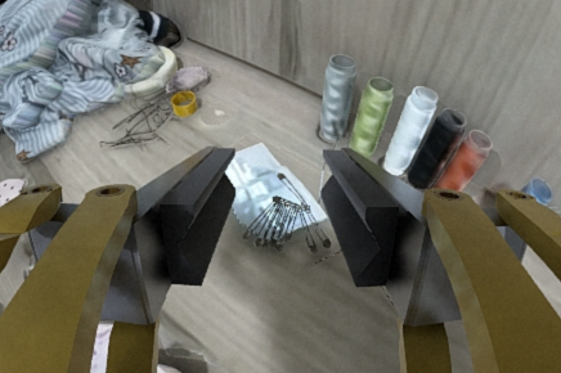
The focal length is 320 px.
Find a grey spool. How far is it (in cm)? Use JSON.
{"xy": [341, 88], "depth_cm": 16.7}
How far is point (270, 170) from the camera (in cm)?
18.6
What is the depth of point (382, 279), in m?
0.070
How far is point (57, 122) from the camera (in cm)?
19.8
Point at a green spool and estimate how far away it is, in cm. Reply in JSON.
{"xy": [375, 98], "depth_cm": 15.5}
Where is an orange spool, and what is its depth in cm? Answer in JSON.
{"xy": [470, 152], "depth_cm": 13.6}
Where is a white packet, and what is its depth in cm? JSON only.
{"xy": [251, 174], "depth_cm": 18.4}
